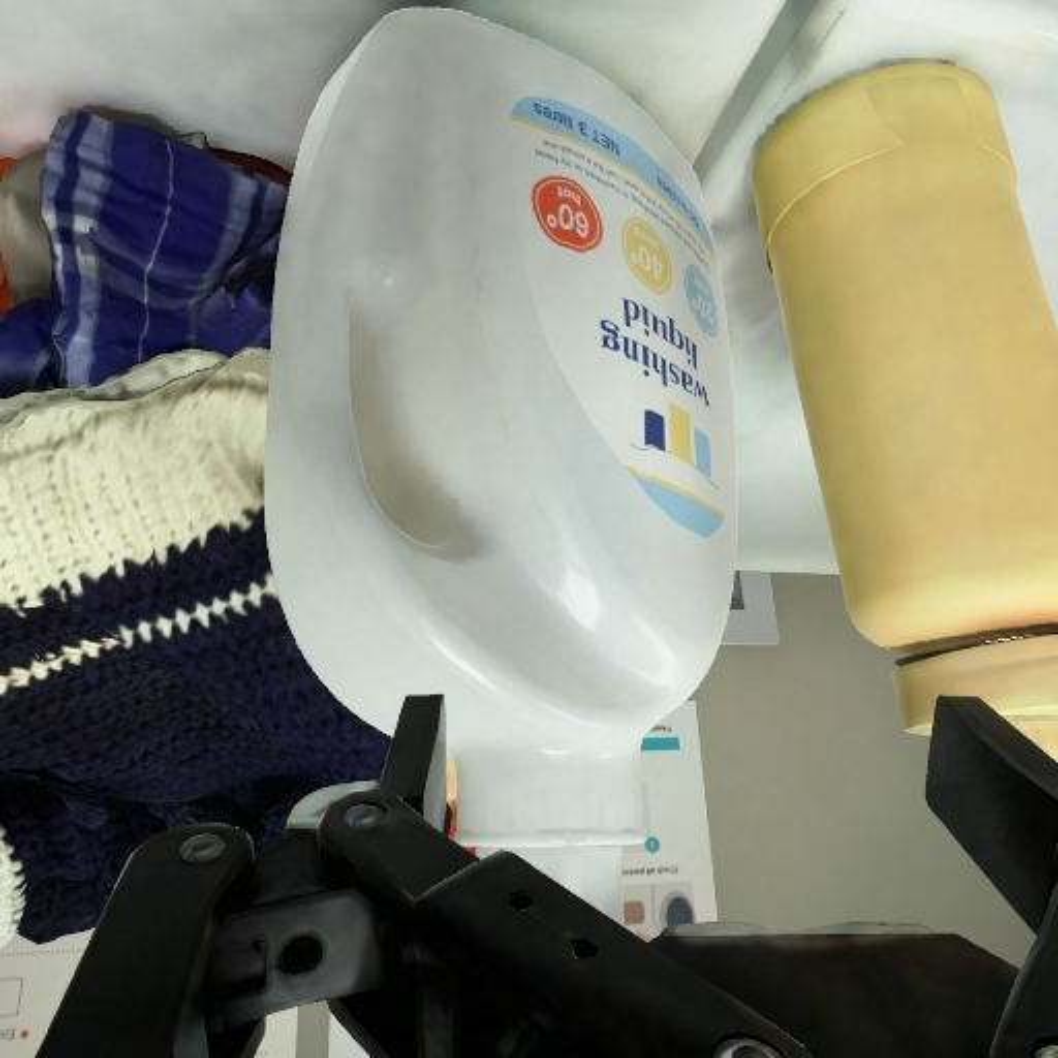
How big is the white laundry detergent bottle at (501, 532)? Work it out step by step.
Actual size ≈ 26.7 cm
Edge pixels: (501, 24), (501, 846)
Apparent size = 846 - 24 = 822 px
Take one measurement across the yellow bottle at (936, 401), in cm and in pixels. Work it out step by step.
Actual size ≈ 20.8 cm
Edge pixels: (860, 74), (992, 642)
Apparent size = √((992 - 860)² + (642 - 74)²) = 583 px
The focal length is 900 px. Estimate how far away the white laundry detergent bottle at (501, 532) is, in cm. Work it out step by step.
Depth = focal length × actual size / apparent size = 900 × 26.7 / 822 = 29.2 cm
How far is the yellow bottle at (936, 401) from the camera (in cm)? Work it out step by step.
Depth = focal length × actual size / apparent size = 900 × 20.8 / 583 = 32.1 cm
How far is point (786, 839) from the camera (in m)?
0.99
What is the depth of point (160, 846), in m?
0.11
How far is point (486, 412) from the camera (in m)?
0.26
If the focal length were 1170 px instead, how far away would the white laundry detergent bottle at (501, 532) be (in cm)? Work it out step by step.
Depth = focal length × actual size / apparent size = 1170 × 26.7 / 822 = 38.0 cm
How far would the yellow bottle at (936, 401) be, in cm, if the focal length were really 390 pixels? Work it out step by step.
Depth = focal length × actual size / apparent size = 390 × 20.8 / 583 = 13.9 cm
